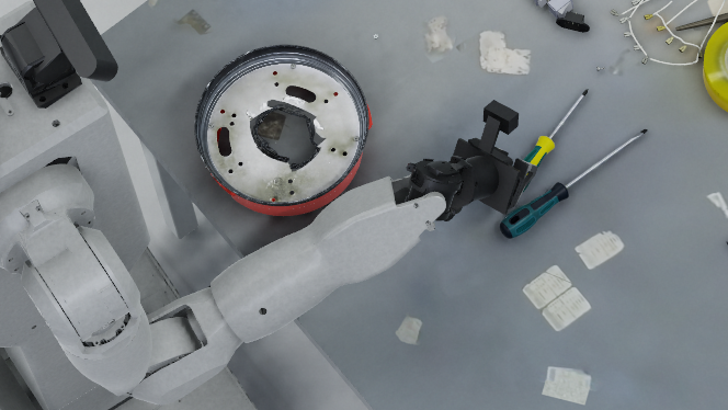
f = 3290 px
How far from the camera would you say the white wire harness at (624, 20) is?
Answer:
15.1 ft
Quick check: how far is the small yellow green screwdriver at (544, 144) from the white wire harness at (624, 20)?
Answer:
0.8 ft
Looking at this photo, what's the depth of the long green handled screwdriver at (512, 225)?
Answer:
14.6 ft
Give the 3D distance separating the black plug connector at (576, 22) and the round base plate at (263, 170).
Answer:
1.6 ft
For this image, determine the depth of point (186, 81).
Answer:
15.1 ft
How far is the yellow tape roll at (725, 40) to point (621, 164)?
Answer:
0.7 ft
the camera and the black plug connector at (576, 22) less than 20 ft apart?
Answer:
yep
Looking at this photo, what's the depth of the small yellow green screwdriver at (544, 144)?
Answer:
14.8 ft
